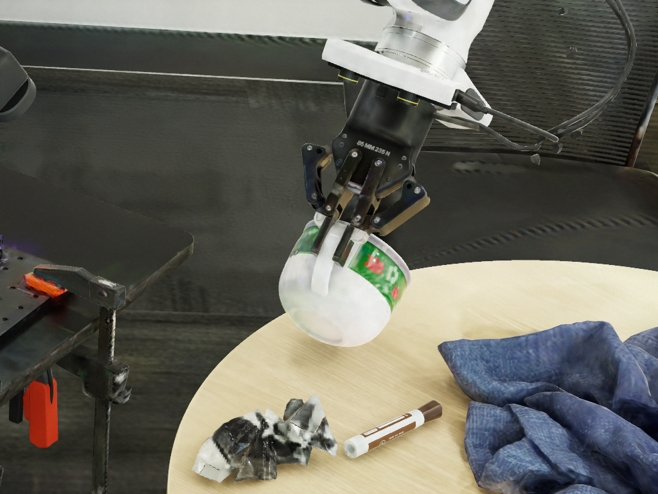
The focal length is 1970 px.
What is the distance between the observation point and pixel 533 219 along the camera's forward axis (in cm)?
280.4

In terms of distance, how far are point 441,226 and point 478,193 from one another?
0.140m

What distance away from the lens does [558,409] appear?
1.869m

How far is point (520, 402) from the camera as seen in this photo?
1.916 m

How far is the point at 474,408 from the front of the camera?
1884 mm

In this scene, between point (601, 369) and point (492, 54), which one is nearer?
point (601, 369)

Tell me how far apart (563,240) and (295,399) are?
3.341 ft

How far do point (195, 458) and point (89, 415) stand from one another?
131.9 cm

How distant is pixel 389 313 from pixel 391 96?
0.715 ft

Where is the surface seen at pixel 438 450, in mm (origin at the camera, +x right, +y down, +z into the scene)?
(104, 192, 1860)

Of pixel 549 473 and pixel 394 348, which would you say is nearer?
pixel 549 473

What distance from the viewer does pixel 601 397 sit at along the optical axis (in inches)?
75.02

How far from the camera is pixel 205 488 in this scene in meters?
1.766

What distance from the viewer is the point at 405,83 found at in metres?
1.801

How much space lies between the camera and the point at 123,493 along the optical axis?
2931 mm

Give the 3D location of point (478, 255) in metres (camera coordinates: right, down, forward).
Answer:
(0.204, 0.012, 2.678)

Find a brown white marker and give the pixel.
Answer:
[356, 443]

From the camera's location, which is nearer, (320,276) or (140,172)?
(320,276)
